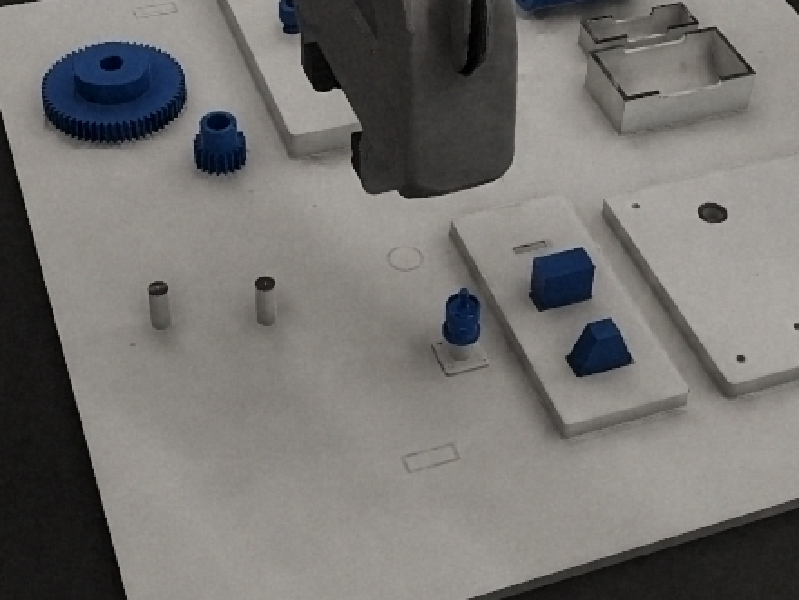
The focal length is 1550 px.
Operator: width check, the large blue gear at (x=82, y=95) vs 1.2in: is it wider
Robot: Yes
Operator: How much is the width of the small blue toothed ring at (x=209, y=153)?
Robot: ~0.9in
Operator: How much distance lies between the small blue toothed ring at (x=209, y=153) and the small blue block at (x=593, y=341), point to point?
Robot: ~7.6in
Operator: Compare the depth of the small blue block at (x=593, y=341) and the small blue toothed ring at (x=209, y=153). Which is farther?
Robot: The small blue toothed ring
